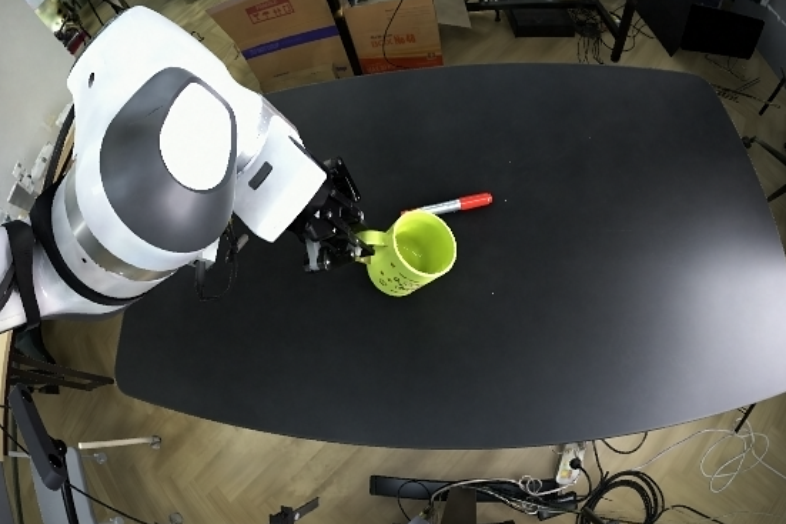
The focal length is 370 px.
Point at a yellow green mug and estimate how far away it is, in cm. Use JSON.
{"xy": [417, 234], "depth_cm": 49.9}
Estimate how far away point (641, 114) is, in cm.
58.6
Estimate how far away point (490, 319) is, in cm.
48.9
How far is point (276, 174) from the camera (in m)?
0.236
